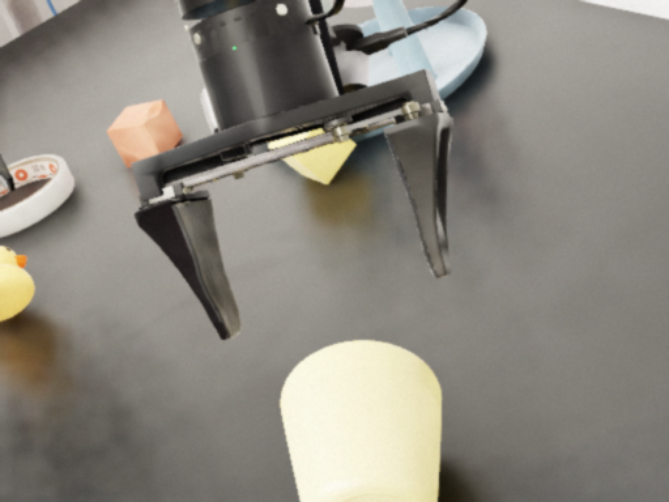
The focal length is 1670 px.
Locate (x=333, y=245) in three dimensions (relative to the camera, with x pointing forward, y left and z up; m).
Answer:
(1.012, 0.000, 0.004)

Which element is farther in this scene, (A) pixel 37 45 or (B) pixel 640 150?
(A) pixel 37 45

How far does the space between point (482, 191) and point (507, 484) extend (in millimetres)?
279

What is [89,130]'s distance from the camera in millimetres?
1336

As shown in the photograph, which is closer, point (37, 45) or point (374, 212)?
point (374, 212)

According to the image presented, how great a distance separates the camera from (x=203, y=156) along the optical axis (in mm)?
757

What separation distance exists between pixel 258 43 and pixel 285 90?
0.078ft

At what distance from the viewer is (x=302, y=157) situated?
42.13 inches

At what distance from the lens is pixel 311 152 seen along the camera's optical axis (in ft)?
3.519

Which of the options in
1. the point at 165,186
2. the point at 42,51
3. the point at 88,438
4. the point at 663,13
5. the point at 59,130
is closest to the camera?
the point at 165,186

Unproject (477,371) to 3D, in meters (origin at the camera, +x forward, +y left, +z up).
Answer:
(0.840, -0.072, -0.061)

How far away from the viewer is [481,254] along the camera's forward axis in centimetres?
93.6

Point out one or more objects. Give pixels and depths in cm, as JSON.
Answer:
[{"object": "white tape roll", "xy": [22, 175], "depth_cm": 128.5}, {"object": "yellow cup", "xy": [373, 417], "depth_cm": 73.0}]

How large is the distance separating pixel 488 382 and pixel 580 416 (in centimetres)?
6.6

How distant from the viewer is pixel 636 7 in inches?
44.31

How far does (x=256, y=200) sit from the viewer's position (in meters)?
1.106

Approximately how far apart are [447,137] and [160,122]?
1.632 feet

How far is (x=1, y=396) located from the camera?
1.014 metres
